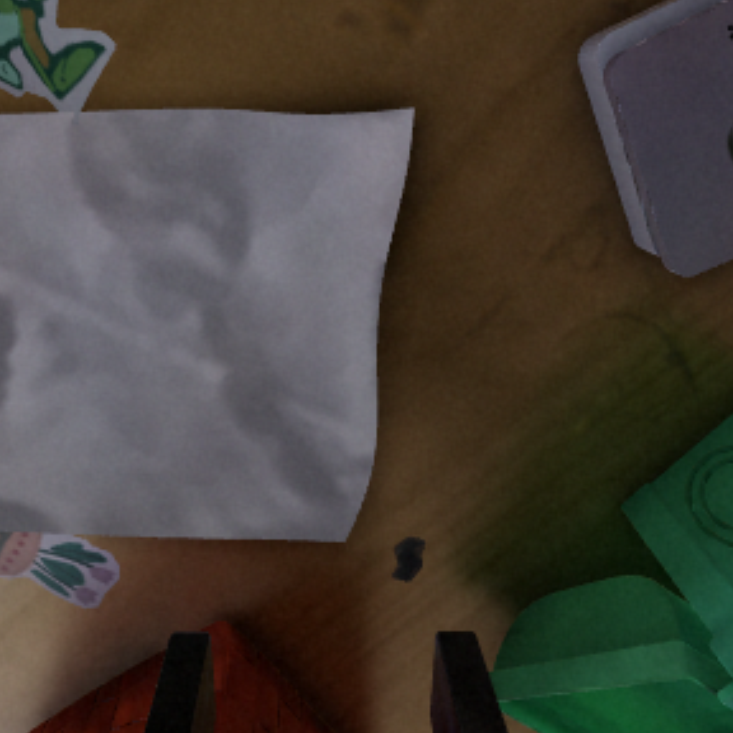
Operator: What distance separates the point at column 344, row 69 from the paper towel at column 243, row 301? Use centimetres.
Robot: 7.8
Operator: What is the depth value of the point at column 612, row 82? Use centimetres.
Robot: 13.4
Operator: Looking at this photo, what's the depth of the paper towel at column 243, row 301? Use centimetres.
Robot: 16.6
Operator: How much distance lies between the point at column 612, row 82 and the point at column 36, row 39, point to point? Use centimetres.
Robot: 15.9
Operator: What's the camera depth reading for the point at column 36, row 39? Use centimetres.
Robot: 12.2
